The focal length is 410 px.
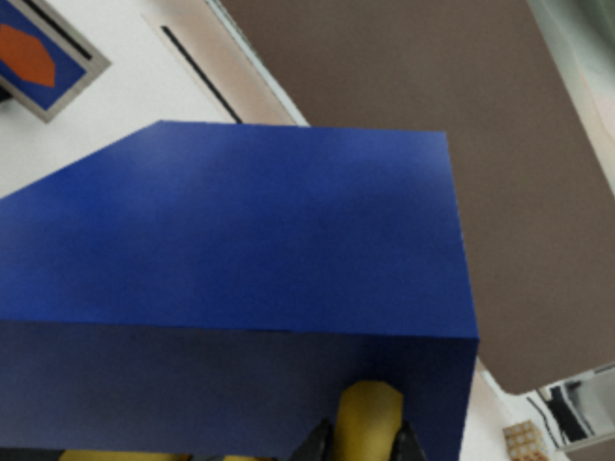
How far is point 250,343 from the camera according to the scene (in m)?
0.106

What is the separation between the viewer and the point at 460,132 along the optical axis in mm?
543

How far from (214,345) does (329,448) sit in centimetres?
3.8

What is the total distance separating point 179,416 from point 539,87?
21.60 inches

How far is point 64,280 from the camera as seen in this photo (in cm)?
13.1

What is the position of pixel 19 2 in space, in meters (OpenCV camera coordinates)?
(-0.142, -0.119, 0.266)

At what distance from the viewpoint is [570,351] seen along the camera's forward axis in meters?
0.638

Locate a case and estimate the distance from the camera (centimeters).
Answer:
(237, 263), 12.9 centimeters

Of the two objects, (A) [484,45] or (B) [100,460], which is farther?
(A) [484,45]

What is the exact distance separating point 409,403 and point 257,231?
7.4cm

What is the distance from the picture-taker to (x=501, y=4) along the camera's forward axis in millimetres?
463

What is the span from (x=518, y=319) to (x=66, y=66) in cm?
66.4

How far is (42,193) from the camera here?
0.185 meters

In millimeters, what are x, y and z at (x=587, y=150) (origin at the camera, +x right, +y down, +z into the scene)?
(390, -113, 494)

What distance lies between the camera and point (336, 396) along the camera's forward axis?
11.0 cm

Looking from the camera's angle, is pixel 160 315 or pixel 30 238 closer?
pixel 160 315

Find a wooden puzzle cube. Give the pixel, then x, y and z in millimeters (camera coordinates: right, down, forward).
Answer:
(525, 439), at (384, 370, 635)

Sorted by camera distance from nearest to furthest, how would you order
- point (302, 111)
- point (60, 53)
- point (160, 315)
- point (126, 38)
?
point (160, 315) < point (60, 53) < point (126, 38) < point (302, 111)

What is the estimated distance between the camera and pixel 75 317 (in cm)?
11.6

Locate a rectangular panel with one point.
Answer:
[4,45]
